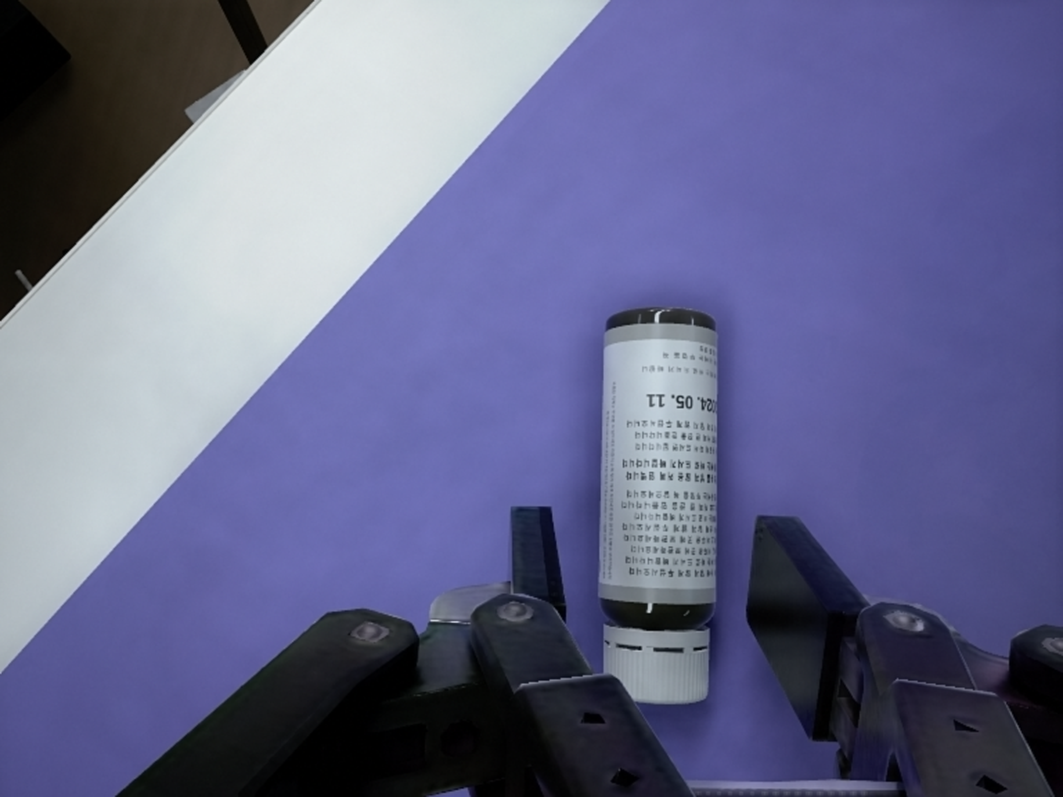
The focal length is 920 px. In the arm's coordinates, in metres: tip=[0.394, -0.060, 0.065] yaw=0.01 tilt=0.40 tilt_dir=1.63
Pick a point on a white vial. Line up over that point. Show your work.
White vial: at (640, 559)
Going straight down, the gripper lands at: (641, 557)
Error right in the image ≈ -0.001 m
Error up in the image ≈ -0.001 m
Image right, in the arm's axes = (cos(yaw), sin(yaw)) = (cos(0.01), sin(0.01)) = (1.000, 0.010)
Image up, in the arm's axes = (-sin(yaw), cos(yaw)) = (-0.010, 1.000)
Move = error right × image right + error up × image up = -0.001 × (1.000, 0.010) + (-0.001) × (-0.010, 1.000) = (-0.001, -0.001) m
Goal = tip + move = (0.394, -0.060) + (-0.001, -0.001) = (0.393, -0.061) m
Distance to move = √((-0.001)² + (-0.001)²) = 0.001 m
Already lined up (within 0.02 m)? 0.001 < 0.02, so yes
